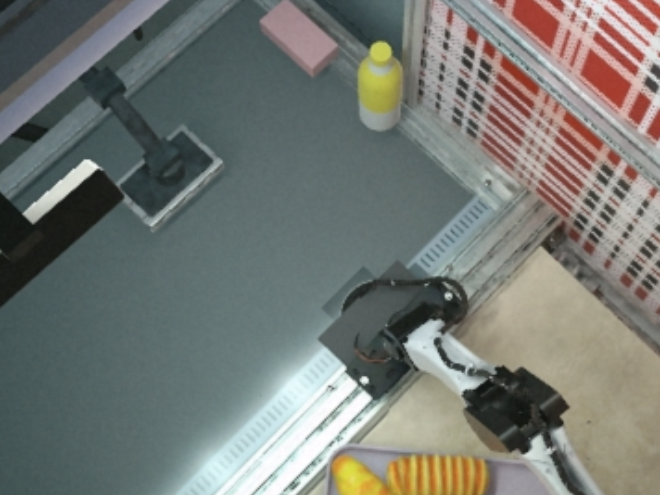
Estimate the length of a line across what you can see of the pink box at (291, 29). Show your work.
Real size ≈ 12.5 cm
Opposite edges: (270, 11), (328, 63)
Apparent size = sqrt((328 - 270)^2 + (63 - 11)^2) = 78 px
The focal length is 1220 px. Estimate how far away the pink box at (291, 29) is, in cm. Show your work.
Distance from the camera = focal length * real size / apparent size = 1220 * 12.5 / 78 = 195.5 cm
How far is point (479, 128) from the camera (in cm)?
189.2
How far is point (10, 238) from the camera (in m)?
0.900
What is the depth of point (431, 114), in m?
1.970
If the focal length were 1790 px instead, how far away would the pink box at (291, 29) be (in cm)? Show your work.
Distance from the camera = focal length * real size / apparent size = 1790 * 12.5 / 78 = 286.9 cm
